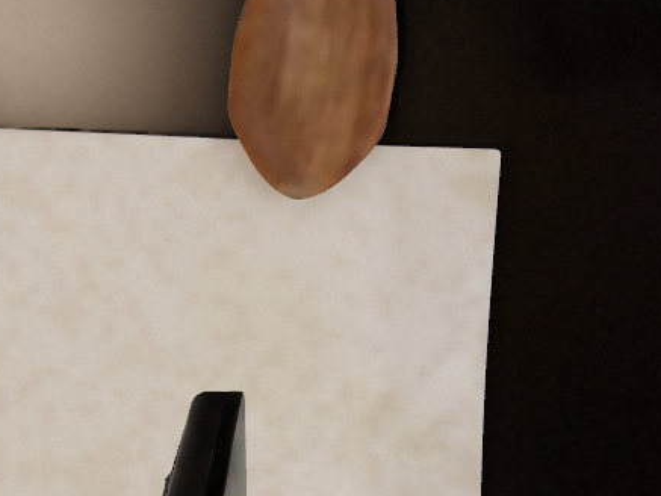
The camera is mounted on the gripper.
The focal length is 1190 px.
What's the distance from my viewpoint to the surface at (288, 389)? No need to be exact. about 37cm
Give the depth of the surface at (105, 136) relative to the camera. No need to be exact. about 34cm
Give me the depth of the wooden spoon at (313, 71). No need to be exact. about 34cm
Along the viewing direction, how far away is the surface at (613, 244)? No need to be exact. about 36cm
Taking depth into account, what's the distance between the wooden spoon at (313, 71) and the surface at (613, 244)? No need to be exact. about 10cm
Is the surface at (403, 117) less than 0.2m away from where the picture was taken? no
